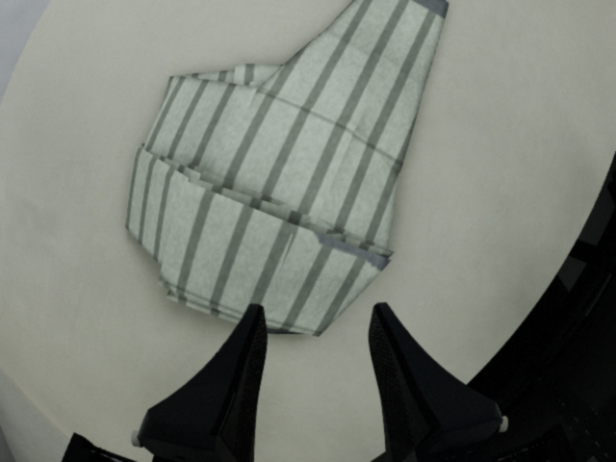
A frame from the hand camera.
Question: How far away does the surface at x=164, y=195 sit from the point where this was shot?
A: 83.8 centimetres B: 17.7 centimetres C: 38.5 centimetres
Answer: B

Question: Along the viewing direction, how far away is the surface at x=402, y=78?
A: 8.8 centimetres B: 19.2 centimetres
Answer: B

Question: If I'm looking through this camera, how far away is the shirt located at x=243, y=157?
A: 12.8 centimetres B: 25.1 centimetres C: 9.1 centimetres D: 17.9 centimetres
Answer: D

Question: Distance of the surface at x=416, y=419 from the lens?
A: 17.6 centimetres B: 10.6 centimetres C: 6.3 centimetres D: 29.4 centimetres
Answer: C

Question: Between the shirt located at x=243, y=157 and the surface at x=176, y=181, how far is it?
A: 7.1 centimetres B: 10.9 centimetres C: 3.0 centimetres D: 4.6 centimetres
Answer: D

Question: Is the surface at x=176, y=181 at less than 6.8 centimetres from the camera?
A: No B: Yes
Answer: A

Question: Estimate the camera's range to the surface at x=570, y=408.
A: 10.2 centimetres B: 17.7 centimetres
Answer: B

